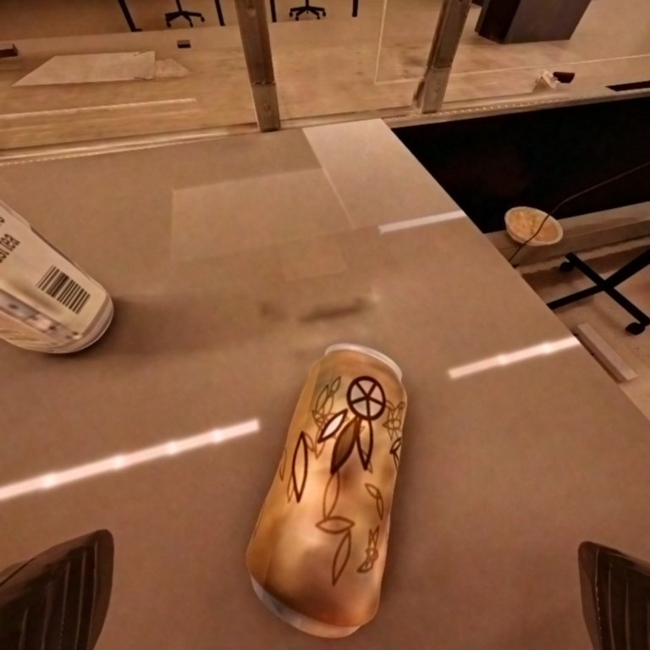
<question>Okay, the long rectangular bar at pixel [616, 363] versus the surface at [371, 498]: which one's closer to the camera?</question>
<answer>Closer: the surface at [371, 498]</answer>
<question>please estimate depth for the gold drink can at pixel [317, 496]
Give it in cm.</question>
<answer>That's 11.0 centimetres.</answer>
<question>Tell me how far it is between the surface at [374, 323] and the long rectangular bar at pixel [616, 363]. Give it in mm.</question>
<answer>roughly 1503 millimetres</answer>
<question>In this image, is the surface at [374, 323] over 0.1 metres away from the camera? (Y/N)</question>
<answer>Y</answer>
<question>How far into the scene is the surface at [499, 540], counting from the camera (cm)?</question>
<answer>About 15.0 centimetres.</answer>
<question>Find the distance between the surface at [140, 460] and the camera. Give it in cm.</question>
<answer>About 17.2 centimetres from the camera.</answer>
